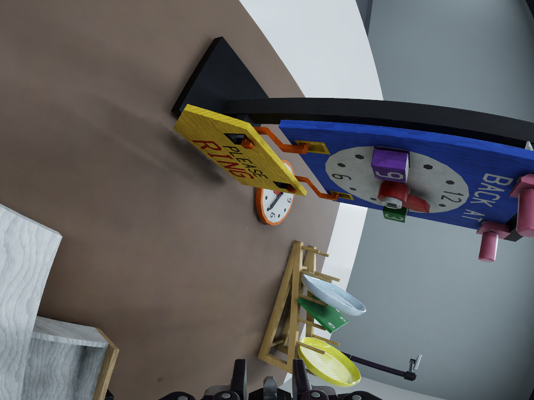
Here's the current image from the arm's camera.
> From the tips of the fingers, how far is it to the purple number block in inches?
6.1 inches, roughly.
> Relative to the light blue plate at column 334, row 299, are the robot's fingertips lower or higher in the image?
The robot's fingertips are lower in the image.
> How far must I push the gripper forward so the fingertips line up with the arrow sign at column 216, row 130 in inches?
I'd say 3.8 inches.
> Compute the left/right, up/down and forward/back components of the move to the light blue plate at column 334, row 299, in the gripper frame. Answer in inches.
The fingertips will meet the light blue plate at column 334, row 299 after a gripper-frame move of 5.5 inches to the right, 2.7 inches down and 16.1 inches forward.
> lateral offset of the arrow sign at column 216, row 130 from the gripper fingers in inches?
About 2.0 inches to the left, I think.
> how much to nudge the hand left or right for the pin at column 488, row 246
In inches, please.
For the pin at column 488, row 246: 8.4 inches to the right.
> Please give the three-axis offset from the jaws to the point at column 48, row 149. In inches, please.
Roughly 7.9 inches to the left, 6.0 inches up and 1.5 inches forward.
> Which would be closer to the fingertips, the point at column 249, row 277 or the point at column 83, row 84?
The point at column 83, row 84 is the closer one.
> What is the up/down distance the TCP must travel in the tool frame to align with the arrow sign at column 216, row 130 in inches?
The arrow sign at column 216, row 130 is 7.0 inches up.
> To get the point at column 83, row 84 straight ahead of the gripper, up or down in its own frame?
For pointing at the point at column 83, row 84, the required vertical shift in the end effector's frame is up.
